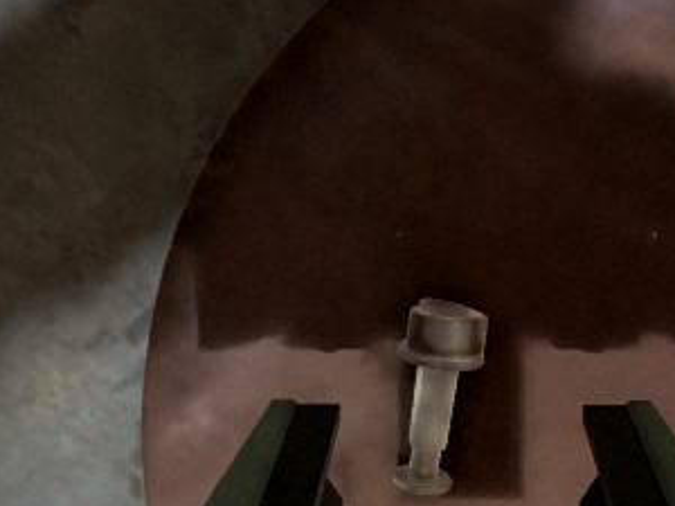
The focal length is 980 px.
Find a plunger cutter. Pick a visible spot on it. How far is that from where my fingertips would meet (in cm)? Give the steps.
Where the fingertips would meet: at (461, 457), depth ≈ 17.1 cm
Plunger cutter: at (435, 329), depth ≈ 21.3 cm
Forward = object depth − fingertip depth = 21.3 − 17.1 = 4.2 cm
Right of the fingertips ≈ -0.5 cm
Down from the fingertips ≈ -1.8 cm
Total distance = √(forward² + right² + down²) = √(4.2² + (-0.5)² + (-1.8)²) = 4.6 cm
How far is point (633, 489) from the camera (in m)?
0.139
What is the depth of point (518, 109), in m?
0.229
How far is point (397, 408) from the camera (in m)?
0.233
